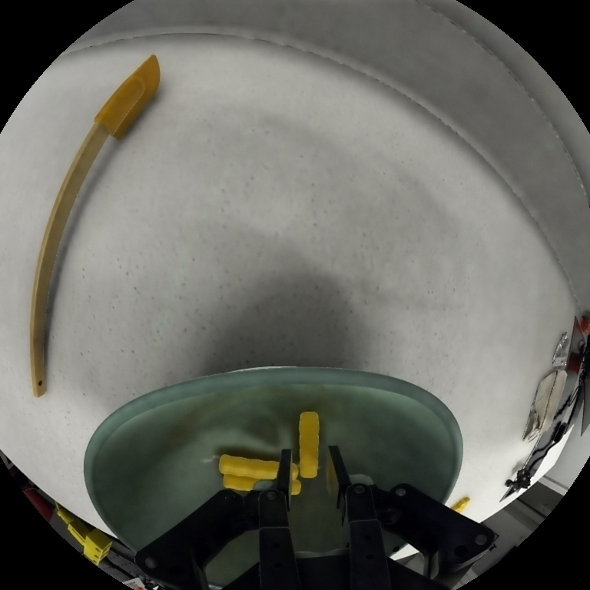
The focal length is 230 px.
Compared with the jaws, the spot at pixel [231, 68] is off to the left.
The remaining forward travel before the fingers are even with the spot at pixel [231, 68] is 0.011 m.
The jaws are nearer to one of the spot at pixel [296, 412] and the spot at pixel [323, 347], namely the spot at pixel [296, 412].
To line the gripper up with the spot at pixel [231, 68] in its own frame, it must move 0.296 m up.
